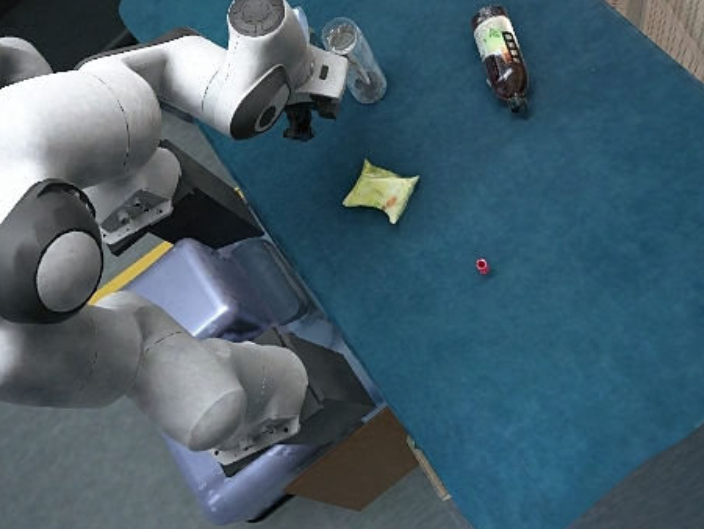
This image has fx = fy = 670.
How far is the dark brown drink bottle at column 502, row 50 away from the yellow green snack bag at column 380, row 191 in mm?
About 311mm.

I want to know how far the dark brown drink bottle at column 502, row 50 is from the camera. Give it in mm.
About 1129mm.

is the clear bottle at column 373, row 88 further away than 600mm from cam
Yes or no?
Yes.

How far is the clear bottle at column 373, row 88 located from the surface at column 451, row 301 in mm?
About 407mm.

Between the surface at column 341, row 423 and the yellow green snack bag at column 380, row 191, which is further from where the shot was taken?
The surface at column 341, row 423.

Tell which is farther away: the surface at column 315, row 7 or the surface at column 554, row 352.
The surface at column 315, row 7.

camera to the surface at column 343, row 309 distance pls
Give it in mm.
About 1172mm.

